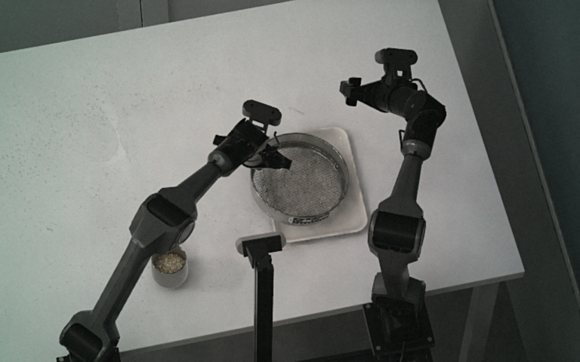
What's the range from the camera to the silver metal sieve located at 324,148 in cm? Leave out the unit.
439
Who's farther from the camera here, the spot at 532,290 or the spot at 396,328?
spot at 532,290
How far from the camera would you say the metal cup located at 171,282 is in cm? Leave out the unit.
422
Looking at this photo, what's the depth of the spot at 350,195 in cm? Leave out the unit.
437
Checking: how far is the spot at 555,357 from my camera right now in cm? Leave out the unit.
473
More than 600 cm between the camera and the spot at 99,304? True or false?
false
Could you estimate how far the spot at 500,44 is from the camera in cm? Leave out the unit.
478
